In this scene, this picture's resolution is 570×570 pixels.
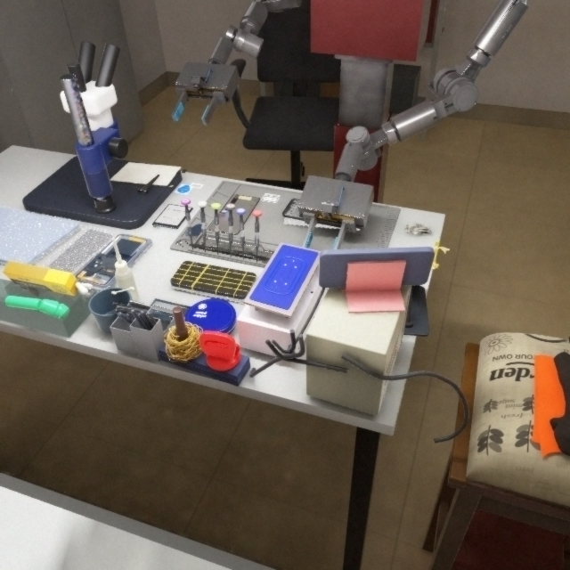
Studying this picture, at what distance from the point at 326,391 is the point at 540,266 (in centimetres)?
183.7

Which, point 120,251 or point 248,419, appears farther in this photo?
point 248,419

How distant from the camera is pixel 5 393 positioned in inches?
75.62

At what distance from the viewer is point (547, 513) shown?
852 millimetres

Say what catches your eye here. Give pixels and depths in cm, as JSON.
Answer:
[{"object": "microscope", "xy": [85, 186], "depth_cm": 136.4}, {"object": "container", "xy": [65, 296], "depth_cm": 102.6}]

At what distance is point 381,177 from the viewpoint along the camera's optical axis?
1596mm

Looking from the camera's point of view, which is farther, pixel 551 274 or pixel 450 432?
pixel 551 274

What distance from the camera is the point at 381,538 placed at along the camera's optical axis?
4.937 ft

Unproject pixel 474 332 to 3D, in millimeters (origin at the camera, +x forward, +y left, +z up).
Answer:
(2076, -717, -181)

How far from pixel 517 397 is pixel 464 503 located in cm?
20.0

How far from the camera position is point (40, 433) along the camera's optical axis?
1792 mm

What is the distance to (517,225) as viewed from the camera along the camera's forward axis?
2586mm

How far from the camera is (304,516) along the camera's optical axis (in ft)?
5.11

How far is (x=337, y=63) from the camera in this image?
8.433 feet

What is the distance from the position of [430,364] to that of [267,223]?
39.28 inches

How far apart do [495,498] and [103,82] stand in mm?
1137

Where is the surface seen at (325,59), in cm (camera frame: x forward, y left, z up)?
(256.5, -19.0, 105.8)

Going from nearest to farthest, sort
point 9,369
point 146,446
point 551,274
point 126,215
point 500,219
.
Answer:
1. point 126,215
2. point 146,446
3. point 9,369
4. point 551,274
5. point 500,219
